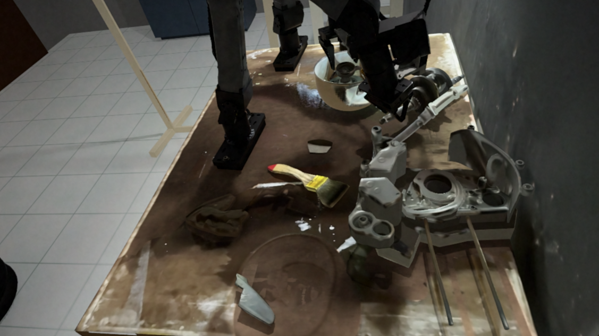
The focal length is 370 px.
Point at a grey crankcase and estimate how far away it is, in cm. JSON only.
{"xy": [414, 210], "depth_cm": 62.2}
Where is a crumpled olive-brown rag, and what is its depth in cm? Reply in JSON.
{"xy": [202, 217], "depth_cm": 73.2}
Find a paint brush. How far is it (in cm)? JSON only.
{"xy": [326, 192], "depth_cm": 74.1}
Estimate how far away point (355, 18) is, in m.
0.605
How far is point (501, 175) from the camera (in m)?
0.640
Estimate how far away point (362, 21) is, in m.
0.606
